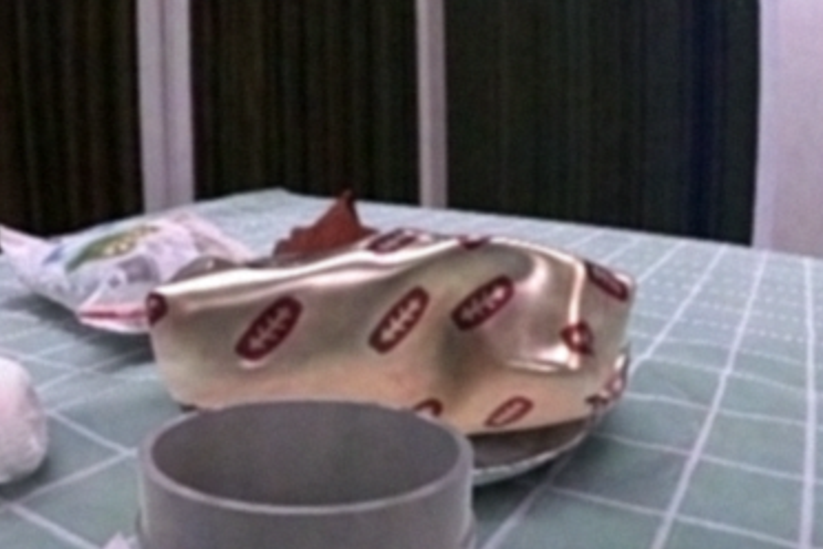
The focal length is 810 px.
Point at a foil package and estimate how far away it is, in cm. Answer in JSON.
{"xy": [217, 324], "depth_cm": 23.0}
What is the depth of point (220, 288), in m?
0.231
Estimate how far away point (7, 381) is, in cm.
21.3
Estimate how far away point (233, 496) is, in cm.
13.1
